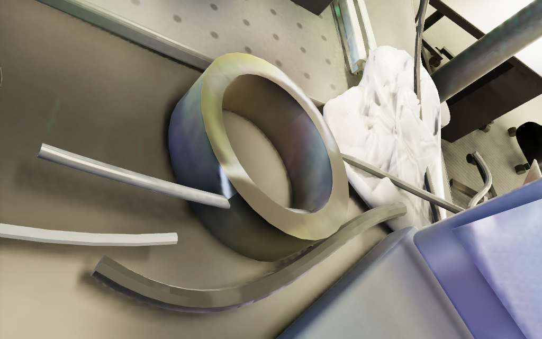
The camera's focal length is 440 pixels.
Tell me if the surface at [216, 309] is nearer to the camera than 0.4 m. yes
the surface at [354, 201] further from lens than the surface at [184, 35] yes
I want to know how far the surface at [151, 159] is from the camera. 0.228 m
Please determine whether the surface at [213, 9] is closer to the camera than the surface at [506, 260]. no
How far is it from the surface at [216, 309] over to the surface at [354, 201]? 0.148 m
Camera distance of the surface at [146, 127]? 0.234 m
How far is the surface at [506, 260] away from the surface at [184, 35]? 0.216 m
